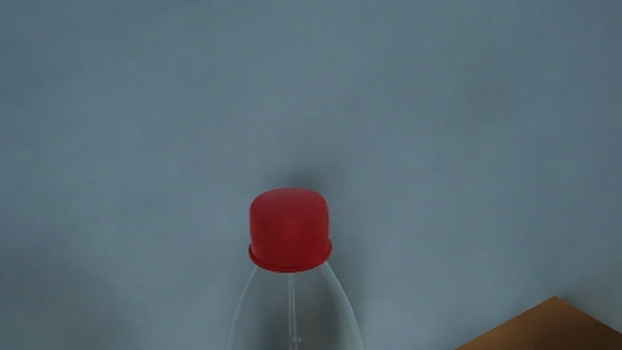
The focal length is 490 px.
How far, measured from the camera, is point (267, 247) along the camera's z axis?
7.00 inches

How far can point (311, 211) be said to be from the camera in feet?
0.580

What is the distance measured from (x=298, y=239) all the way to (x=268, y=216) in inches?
0.53

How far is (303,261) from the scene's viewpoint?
179 mm

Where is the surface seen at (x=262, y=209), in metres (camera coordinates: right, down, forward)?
(-0.018, 0.013, 0.180)

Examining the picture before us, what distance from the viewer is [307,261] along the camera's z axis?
179 mm

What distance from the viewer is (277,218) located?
173 mm

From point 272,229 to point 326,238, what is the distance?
0.023 meters

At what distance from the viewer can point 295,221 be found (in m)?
0.172

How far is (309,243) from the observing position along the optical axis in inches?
6.97

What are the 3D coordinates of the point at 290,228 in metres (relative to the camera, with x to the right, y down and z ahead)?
(-0.007, 0.019, 0.173)

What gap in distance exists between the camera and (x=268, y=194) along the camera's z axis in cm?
19.1

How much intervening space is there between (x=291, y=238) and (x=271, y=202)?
1.8cm

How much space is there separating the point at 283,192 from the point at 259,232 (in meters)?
0.023

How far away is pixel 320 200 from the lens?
0.186 metres

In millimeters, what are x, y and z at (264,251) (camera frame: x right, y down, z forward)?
(-17, 29, 179)

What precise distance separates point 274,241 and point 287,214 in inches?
0.42
